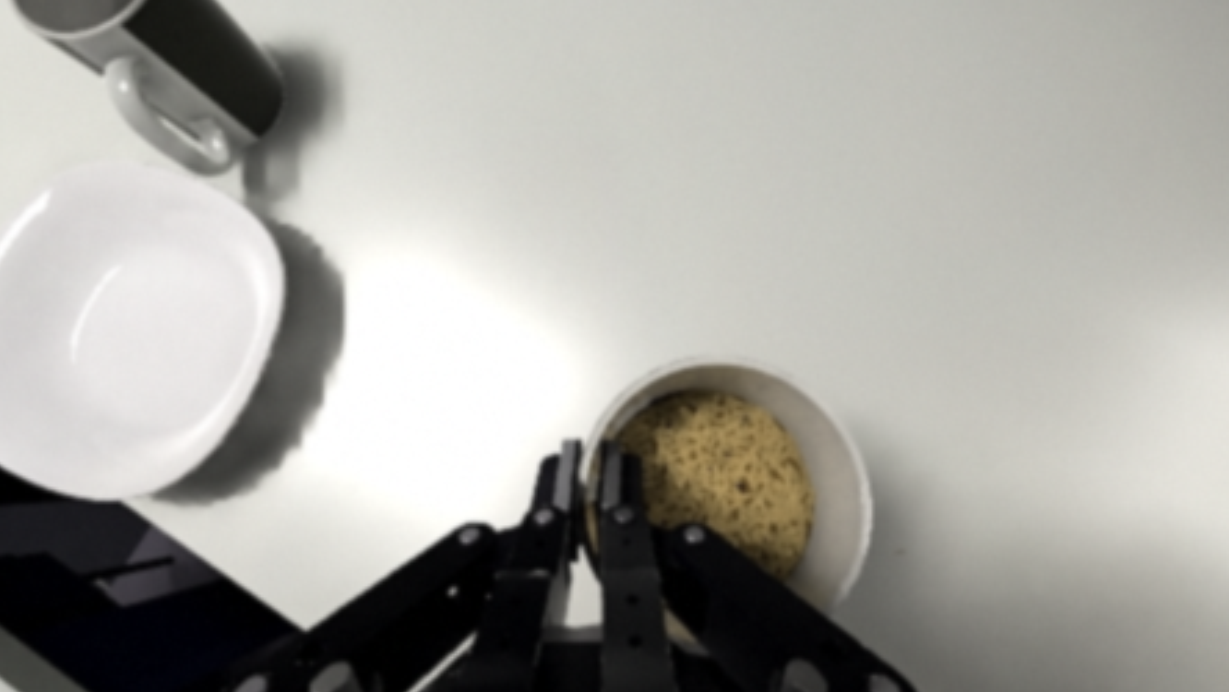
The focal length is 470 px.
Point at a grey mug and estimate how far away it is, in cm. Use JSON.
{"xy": [125, 15], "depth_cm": 25.4}
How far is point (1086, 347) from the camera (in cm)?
30.2
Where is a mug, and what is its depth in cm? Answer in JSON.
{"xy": [823, 590], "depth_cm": 14.3}
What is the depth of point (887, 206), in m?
0.321
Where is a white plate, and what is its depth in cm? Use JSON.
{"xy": [37, 350], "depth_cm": 32.0}
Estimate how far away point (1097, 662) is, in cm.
27.8
